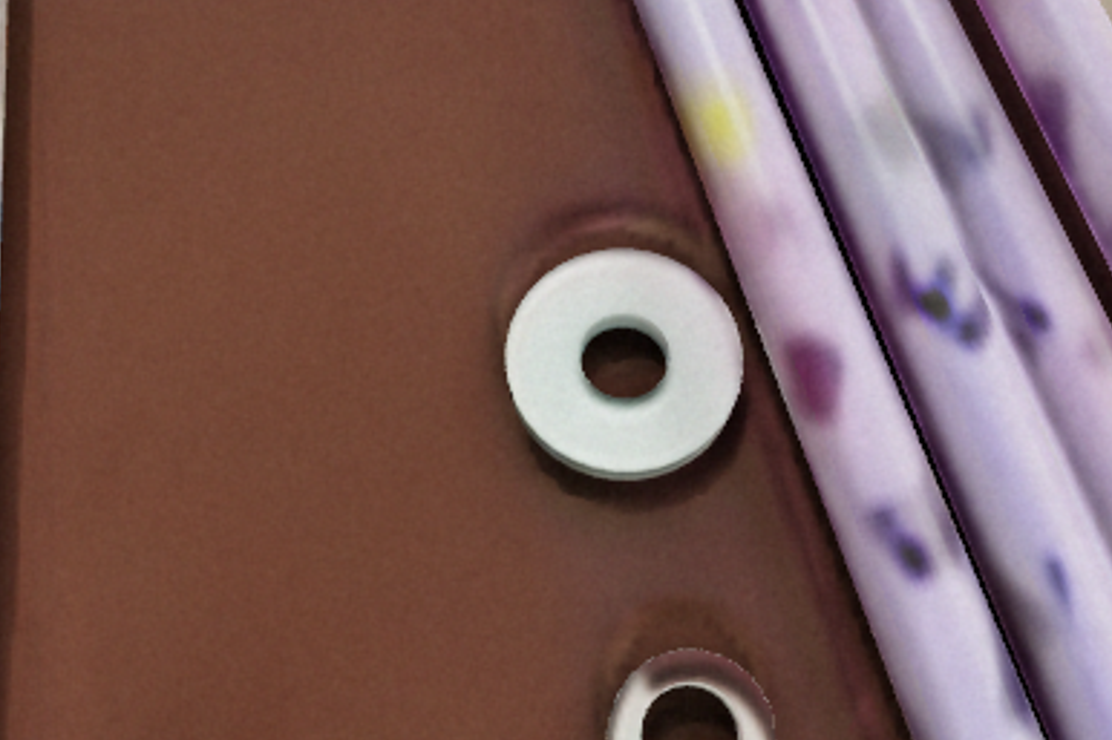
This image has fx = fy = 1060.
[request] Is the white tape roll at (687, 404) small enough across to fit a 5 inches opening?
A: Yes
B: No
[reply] A
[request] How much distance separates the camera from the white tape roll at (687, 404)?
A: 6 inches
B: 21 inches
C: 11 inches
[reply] C
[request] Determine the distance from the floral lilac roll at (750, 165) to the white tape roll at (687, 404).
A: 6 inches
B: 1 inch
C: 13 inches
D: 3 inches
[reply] D
